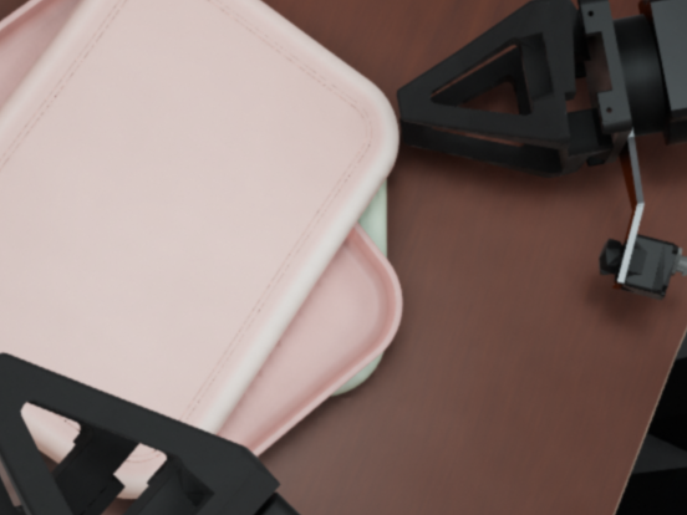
Query: Please report the distance between the lens and point (157, 514).
a) 6.5 in b) 22.0 in c) 12.0 in
Result: b
Query: Find the real distance, not the image one, between point (202, 455) and point (504, 510).
a) 17.5 in b) 8.9 in c) 34.5 in
Result: a
Query: what depth is point (112, 506) at
a) 76.2 in b) 18.0 in c) 156.8 in d) 37.0 in
Result: d
Query: What's the range from the camera to point (469, 322)?
a) 74.9 in b) 39.1 in
Result: b
Query: Which object has the greater depth, point (202, 455) or point (504, 510)?
a) point (504, 510) b) point (202, 455)
Result: a
Query: Can you estimate how far point (112, 506) is from point (157, 514)?
a) 7.5 in b) 3.7 in c) 15.3 in
Result: c
Query: Point (518, 495) and point (469, 322): distance?
a) 3.6 in b) 2.4 in
Result: a
